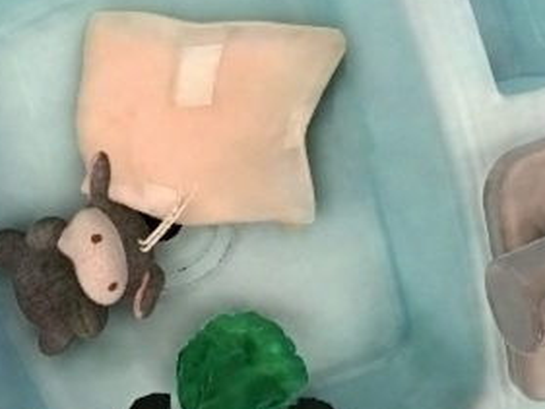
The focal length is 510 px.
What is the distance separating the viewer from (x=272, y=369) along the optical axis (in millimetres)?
172

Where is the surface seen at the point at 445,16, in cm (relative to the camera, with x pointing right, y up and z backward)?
(5.0, 5.4, -13.5)

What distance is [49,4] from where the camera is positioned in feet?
0.558

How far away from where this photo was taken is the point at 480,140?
0.142 meters

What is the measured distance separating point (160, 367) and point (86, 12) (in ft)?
0.481

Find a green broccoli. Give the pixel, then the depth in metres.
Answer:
[239, 380], 0.168 metres

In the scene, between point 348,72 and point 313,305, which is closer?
point 348,72

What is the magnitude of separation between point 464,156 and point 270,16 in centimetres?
8.9

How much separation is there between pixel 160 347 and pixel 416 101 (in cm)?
13.8

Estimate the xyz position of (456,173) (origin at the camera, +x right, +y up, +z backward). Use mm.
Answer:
(55, 9, -145)

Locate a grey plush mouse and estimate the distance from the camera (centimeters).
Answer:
(61, 291), 17.5 centimeters

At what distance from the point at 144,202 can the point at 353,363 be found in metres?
0.112

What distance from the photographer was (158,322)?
0.655 ft

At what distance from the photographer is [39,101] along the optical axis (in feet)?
0.587

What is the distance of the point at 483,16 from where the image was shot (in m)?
0.173

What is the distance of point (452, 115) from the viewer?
5.51 inches

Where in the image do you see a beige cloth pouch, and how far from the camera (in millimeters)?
(216, 134), 168 millimeters

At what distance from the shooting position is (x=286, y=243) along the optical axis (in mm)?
199

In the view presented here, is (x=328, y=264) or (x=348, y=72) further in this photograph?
(x=328, y=264)
